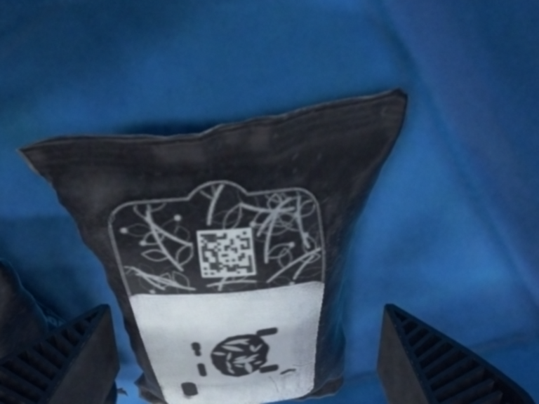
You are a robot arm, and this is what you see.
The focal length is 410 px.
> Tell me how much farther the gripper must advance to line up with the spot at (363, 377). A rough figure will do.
2 centimeters or so.
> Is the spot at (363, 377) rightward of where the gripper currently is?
yes
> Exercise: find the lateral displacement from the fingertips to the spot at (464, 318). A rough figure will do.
It comes to 8 centimeters to the right.
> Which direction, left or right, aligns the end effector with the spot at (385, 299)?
Right, I think.
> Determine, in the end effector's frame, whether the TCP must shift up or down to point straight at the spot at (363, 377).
It's down.
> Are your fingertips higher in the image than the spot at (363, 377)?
Yes.
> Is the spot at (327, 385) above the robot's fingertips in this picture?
No.
